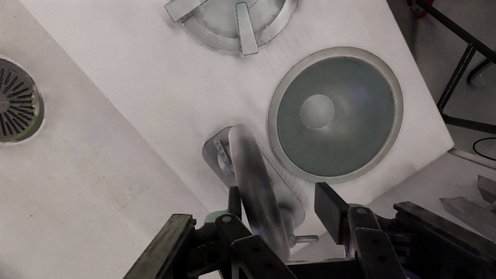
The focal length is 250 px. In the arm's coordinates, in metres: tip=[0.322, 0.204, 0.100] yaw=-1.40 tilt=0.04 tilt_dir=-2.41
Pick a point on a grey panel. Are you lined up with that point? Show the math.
Grey panel: at (471, 157)
Spot straight below the gripper: (255, 145)
Gap right in the image ≈ 0.256 m
Gap up in the image ≈ -0.023 m
Image right, in the arm's axes = (cos(yaw), sin(yaw)) = (cos(-1.40), sin(-1.40)) = (0.170, -0.985)
Image up, in the arm's axes = (-sin(yaw), cos(yaw)) = (0.985, 0.170)
Move = gap right · image right + gap up · image up = 0.256 · (0.170, -0.985) + (-0.023) · (0.985, 0.170) = (0.021, -0.256) m
Target = tip + move = (0.322, 0.204) + (0.021, -0.256) = (0.343, -0.052) m
Distance to move = √(0.021² + (-0.256)²) = 0.257 m
Lined up (within 0.02 m)? 0.257 ≥ 0.02, so no
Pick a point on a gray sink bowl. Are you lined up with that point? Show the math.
Gray sink bowl: at (359, 104)
Spot straight below the gripper: (255, 145)
Gap right in the image ≈ 0.150 m
Gap up in the image ≈ 0.035 m
Image right, in the arm's axes = (cos(yaw), sin(yaw)) = (cos(-1.40), sin(-1.40)) = (0.170, -0.985)
Image up, in the arm's axes = (-sin(yaw), cos(yaw)) = (0.985, 0.170)
Move = gap right · image right + gap up · image up = 0.150 · (0.170, -0.985) + 0.035 · (0.985, 0.170) = (0.060, -0.142) m
Target = tip + move = (0.322, 0.204) + (0.060, -0.142) = (0.382, 0.062) m
Distance to move = √(0.060² + (-0.142)²) = 0.154 m
Lined up (within 0.02 m)? 0.154 ≥ 0.02, so no
